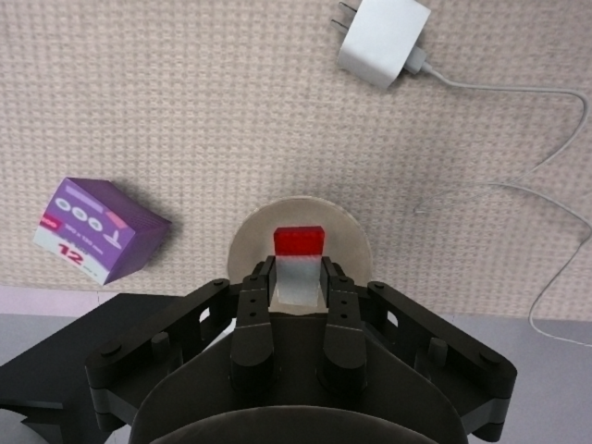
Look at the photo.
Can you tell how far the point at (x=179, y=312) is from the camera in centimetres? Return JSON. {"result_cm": 8.2}
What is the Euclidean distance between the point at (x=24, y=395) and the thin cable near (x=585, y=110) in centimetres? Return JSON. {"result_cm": 67.8}
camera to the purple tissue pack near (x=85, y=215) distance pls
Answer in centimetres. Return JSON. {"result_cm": 15.8}
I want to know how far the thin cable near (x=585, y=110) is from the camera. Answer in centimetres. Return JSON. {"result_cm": 15.2}
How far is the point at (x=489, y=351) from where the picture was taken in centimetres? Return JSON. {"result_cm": 6.3}
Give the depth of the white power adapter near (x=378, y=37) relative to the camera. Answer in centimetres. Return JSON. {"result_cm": 14.3}
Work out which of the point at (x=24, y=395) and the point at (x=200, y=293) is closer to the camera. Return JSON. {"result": "point at (x=200, y=293)"}
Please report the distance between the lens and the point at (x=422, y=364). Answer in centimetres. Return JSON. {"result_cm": 6.8}
